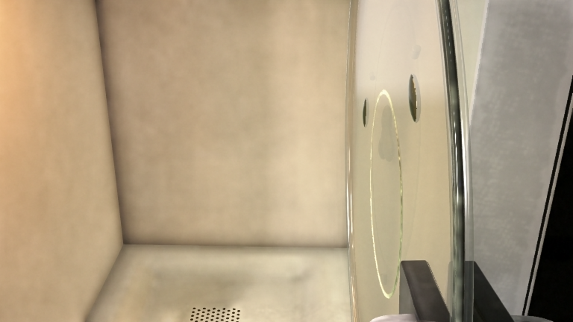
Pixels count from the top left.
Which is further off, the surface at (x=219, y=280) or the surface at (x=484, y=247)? The surface at (x=219, y=280) is the more distant one.
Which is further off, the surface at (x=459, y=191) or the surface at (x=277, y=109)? The surface at (x=277, y=109) is the more distant one.
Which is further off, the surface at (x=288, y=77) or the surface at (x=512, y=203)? The surface at (x=288, y=77) is the more distant one.
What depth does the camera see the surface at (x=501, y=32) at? That's 163 mm.
